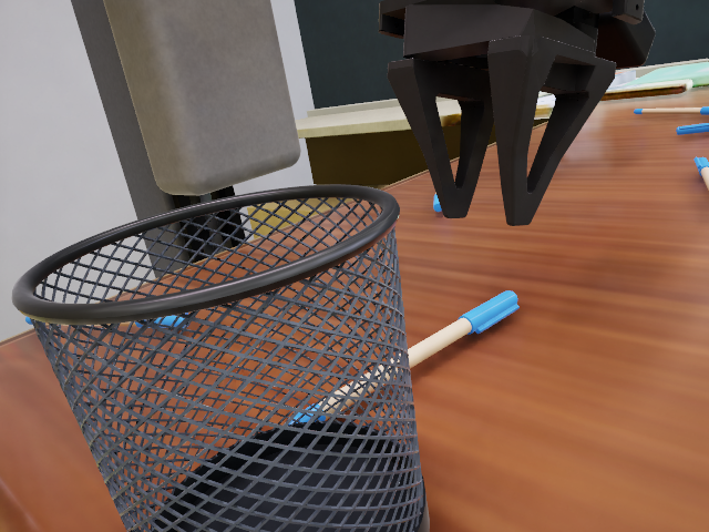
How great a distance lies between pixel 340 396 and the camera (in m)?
0.12

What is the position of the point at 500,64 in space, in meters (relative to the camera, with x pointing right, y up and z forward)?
(0.057, 0.079, 0.225)

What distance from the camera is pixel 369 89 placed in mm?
1857

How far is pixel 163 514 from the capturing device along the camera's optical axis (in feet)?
0.58

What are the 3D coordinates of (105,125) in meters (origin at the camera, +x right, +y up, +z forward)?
(-0.820, 0.462, 1.891)

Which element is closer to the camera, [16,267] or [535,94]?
[535,94]

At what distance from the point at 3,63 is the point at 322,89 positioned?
96.9 centimetres

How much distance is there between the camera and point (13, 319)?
1757 millimetres

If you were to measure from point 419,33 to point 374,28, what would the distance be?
1628 mm

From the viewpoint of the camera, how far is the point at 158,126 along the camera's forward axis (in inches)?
23.89

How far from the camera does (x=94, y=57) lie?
2.346 ft

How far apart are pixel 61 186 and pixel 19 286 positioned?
75.20 inches

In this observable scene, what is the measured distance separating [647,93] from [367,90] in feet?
3.43

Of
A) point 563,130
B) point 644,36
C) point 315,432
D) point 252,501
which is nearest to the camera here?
point 315,432

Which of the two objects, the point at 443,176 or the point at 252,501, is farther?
the point at 443,176

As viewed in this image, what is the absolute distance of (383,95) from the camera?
1826 mm

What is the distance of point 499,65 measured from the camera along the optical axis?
0.23m
